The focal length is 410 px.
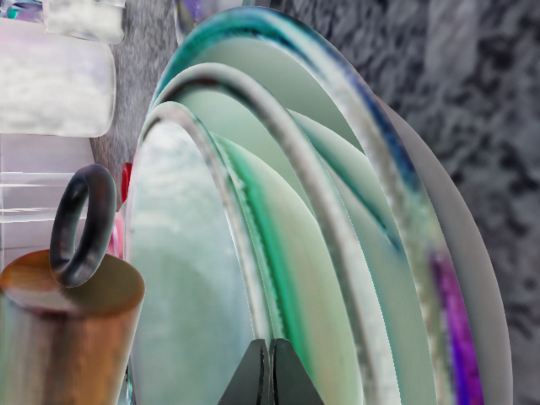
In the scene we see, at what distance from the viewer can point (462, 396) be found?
0.245 ft

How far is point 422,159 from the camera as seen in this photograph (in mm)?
112

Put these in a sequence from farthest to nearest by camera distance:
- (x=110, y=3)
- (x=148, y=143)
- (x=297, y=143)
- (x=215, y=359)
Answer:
(x=110, y=3)
(x=215, y=359)
(x=148, y=143)
(x=297, y=143)

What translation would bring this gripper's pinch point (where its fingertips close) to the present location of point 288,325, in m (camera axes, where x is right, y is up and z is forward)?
(0.005, 0.006, 0.011)

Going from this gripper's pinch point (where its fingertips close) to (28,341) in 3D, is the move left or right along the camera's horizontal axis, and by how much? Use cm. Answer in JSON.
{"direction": "left", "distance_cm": 5.0}

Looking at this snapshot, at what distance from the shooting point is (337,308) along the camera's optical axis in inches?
4.91

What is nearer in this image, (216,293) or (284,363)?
(284,363)

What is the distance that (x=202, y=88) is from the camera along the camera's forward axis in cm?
15.8

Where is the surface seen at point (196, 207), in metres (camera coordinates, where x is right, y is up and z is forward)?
(-0.044, -0.003, 0.248)

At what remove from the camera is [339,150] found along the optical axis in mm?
132

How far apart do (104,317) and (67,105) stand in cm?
62.8

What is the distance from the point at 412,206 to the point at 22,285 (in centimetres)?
8.5

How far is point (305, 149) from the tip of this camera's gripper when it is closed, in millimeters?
52

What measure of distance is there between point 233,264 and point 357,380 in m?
0.138

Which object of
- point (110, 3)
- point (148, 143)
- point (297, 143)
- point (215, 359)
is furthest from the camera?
point (110, 3)

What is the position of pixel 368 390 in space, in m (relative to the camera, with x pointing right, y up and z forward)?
(0.021, -0.039, 0.087)

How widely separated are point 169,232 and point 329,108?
129mm

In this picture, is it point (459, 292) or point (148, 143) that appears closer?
point (459, 292)

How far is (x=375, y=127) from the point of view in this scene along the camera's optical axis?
0.300 ft

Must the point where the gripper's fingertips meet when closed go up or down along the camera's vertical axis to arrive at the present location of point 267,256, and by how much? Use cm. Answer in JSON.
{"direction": "up", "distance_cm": 2.3}

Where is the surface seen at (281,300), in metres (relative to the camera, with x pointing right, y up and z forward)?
(0.003, -0.025, 0.106)

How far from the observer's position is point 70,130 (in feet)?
2.193

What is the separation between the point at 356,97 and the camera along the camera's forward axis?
0.317ft

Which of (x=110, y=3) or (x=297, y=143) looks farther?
(x=110, y=3)

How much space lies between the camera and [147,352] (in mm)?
265

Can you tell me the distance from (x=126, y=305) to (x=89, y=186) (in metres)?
0.029

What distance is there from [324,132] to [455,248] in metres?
0.061
